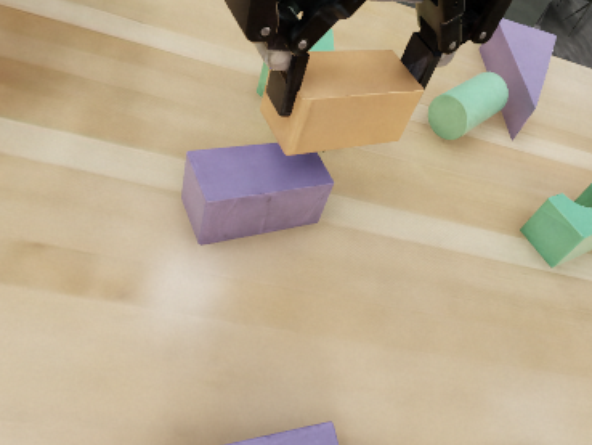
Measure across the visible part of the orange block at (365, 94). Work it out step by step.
Physical span ≈ 8.9 cm
Edge pixels: (259, 108), (423, 87)
Span in the image = sqrt((423 - 259)^2 + (108 - 87)^2) = 165 px
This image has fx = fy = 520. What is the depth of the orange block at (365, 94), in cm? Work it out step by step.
Distance from the camera = focal length * physical span / span in the image = 520 * 8.9 / 165 = 28.0 cm
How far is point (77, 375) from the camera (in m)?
0.23
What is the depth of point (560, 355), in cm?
32.8
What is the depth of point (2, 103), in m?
0.31
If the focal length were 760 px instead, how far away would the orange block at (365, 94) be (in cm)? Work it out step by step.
Distance from the camera = focal length * physical span / span in the image = 760 * 8.9 / 165 = 41.0 cm
